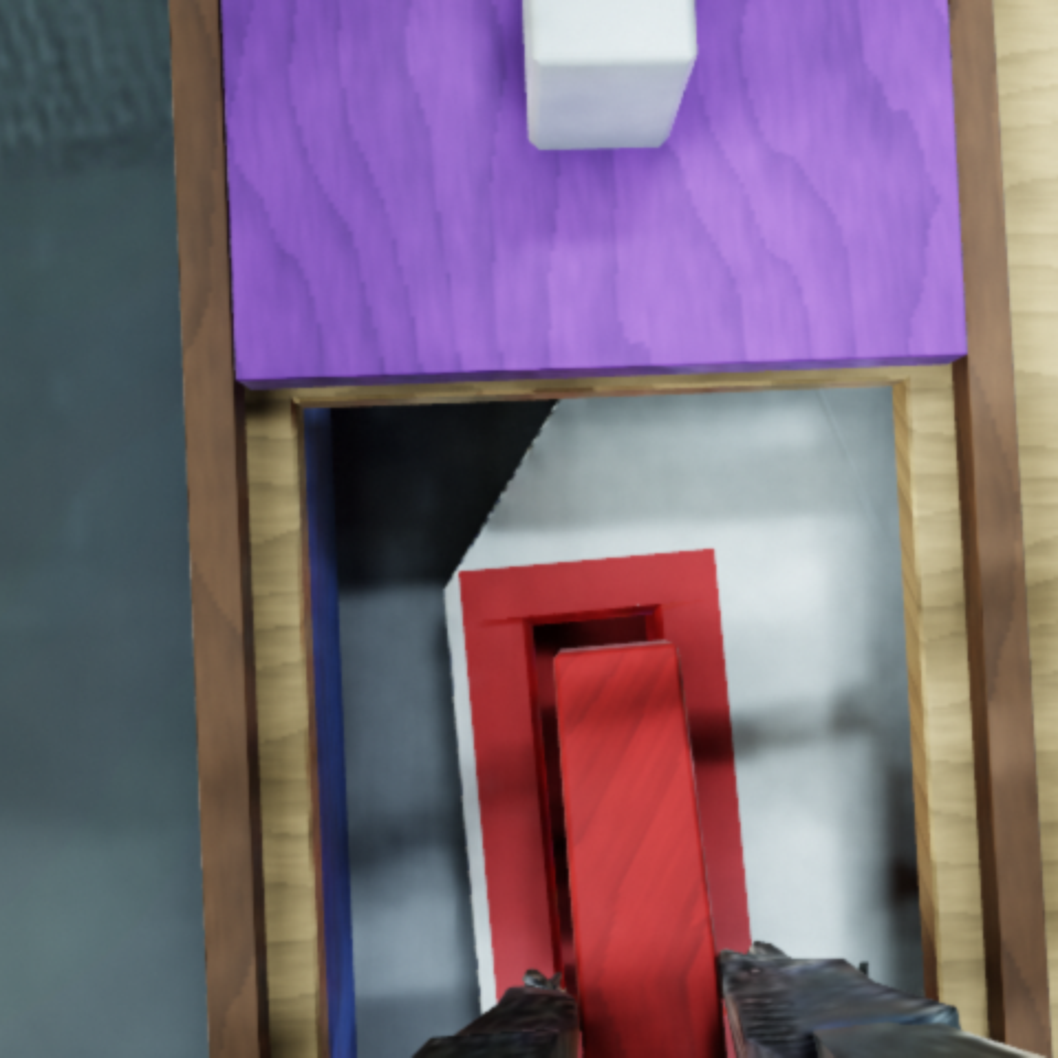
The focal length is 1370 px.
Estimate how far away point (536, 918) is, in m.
0.168
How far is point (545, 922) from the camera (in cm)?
16.8
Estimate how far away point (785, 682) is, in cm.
17.1
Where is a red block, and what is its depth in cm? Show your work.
Position in the image: (616, 871)
Edge pixels: (568, 859), (702, 847)
Span in the image = √((702 - 568)² + (859 - 847)²) = 135 px
Actual span ≈ 1.4 cm
Depth = focal length · actual span / span in the image = 1370 · 1.4 / 135 = 14.2 cm
